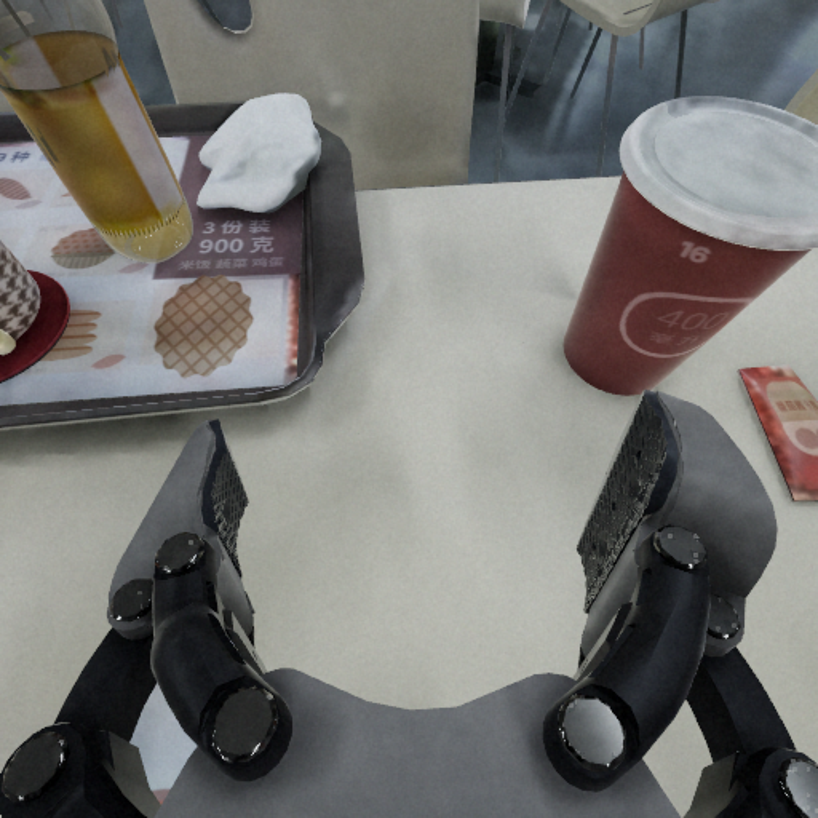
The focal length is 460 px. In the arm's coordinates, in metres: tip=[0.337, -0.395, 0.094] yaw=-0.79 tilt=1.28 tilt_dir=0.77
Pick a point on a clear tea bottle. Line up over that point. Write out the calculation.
Clear tea bottle: at (142, 197)
Going straight down, the gripper lands at: (411, 519)
Gap right in the picture ≈ -0.155 m
Gap up in the picture ≈ 0.165 m
Picture right, in the arm's axes = (cos(yaw), sin(yaw)) = (cos(-0.79), sin(-0.79)) = (0.704, -0.710)
Picture up, in the arm's axes = (-sin(yaw), cos(yaw)) = (0.710, 0.704)
Move = gap right × picture right + gap up × picture up = -0.155 × (0.704, -0.710) + 0.165 × (0.710, 0.704) = (0.008, 0.226) m
New position = tip + move = (0.337, -0.395) + (0.008, 0.226) = (0.345, -0.169) m
Distance to move = √(0.008² + 0.226²) = 0.226 m
Lined up already (within 0.02 m)? 0.226 ≥ 0.02, so no
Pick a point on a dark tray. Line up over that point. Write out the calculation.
Dark tray: at (331, 294)
Going straight down, the gripper lands at: (411, 519)
Gap right in the picture ≈ -0.049 m
Gap up in the picture ≈ 0.128 m
Picture right, in the arm's axes = (cos(yaw), sin(yaw)) = (cos(-0.79), sin(-0.79)) = (0.704, -0.710)
Picture up, in the arm's axes = (-sin(yaw), cos(yaw)) = (0.710, 0.704)
Move = gap right × picture right + gap up × picture up = -0.049 × (0.704, -0.710) + 0.128 × (0.710, 0.704) = (0.056, 0.125) m
New position = tip + move = (0.337, -0.395) + (0.056, 0.125) = (0.393, -0.270) m
Distance to move = √(0.056² + 0.125²) = 0.137 m
Lined up already (within 0.02 m)? 0.137 ≥ 0.02, so no
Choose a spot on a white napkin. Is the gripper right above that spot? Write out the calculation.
White napkin: at (256, 176)
Going straight down, the gripper lands at: (411, 519)
Gap right in the picture ≈ -0.110 m
Gap up in the picture ≈ 0.229 m
Picture right, in the arm's axes = (cos(yaw), sin(yaw)) = (cos(-0.79), sin(-0.79)) = (0.704, -0.710)
Picture up, in the arm's axes = (-sin(yaw), cos(yaw)) = (0.710, 0.704)
Move = gap right × picture right + gap up × picture up = -0.110 × (0.704, -0.710) + 0.229 × (0.710, 0.704) = (0.085, 0.239) m
New position = tip + move = (0.337, -0.395) + (0.085, 0.239) = (0.422, -0.156) m
Distance to move = √(0.085² + 0.239²) = 0.254 m
Lined up (within 0.02 m)? 0.254 ≥ 0.02, so no
